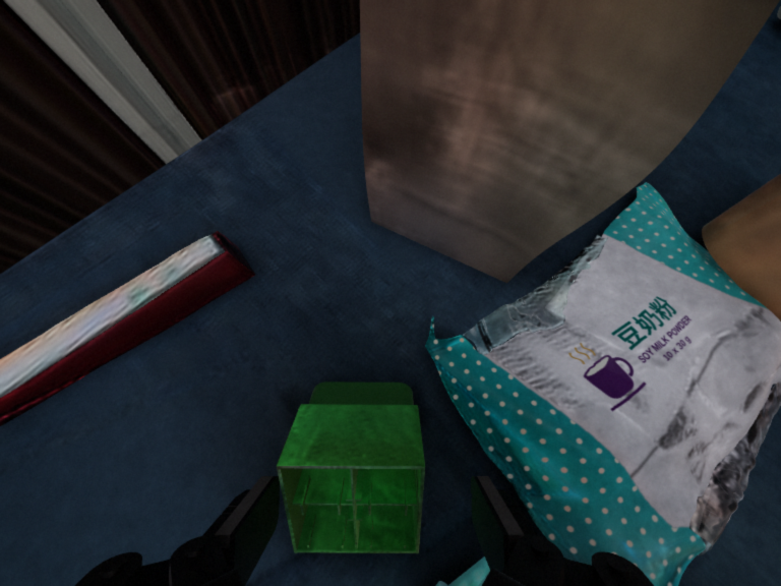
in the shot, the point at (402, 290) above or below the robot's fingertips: above
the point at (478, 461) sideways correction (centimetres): right by 6
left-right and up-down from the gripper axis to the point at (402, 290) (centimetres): right by 2 and up by 10
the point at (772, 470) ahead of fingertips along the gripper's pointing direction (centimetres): 4
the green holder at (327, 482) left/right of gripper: left
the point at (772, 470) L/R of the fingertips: right
